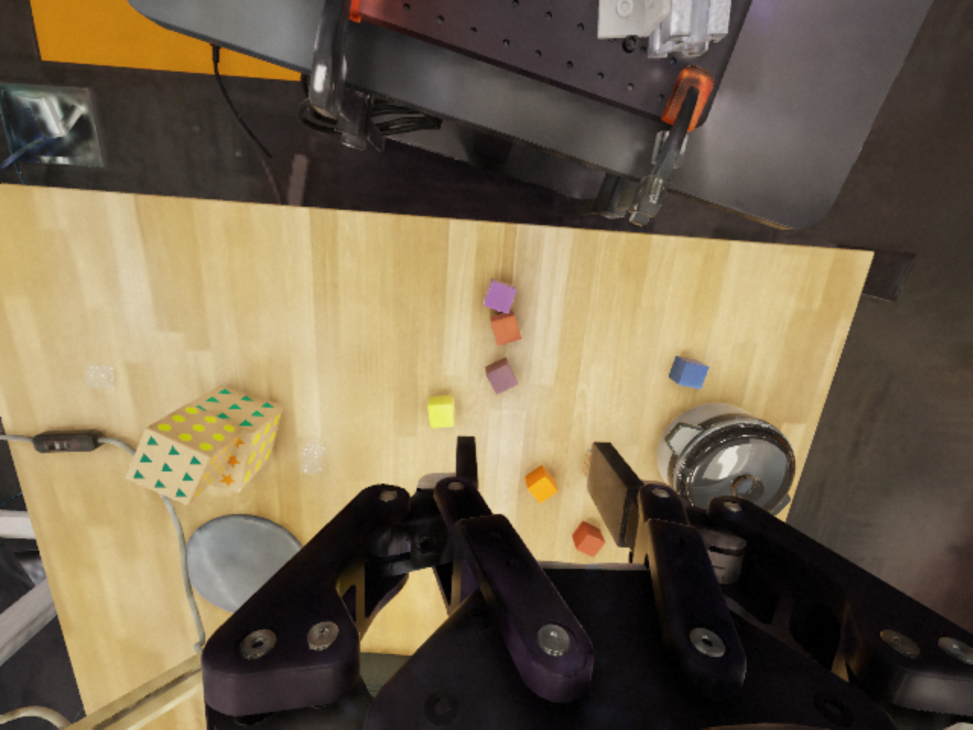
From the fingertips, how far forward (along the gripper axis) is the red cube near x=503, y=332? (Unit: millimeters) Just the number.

260

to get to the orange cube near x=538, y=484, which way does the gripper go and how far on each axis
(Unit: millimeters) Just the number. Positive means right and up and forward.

53, -165, 270

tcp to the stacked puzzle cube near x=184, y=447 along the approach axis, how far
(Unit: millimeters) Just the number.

173

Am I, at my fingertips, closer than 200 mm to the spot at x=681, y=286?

No

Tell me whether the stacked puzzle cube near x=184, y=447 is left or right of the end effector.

left

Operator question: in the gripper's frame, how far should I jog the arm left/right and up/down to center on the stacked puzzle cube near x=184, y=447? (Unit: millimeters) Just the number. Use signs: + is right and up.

-254, -70

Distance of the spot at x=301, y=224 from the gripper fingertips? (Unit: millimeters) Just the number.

356

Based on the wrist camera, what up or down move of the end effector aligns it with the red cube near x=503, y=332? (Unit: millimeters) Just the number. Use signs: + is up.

8

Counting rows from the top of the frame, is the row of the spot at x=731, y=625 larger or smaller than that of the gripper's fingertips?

Larger

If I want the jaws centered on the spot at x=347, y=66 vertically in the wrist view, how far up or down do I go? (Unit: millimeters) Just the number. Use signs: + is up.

226

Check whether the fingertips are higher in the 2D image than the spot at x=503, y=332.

No

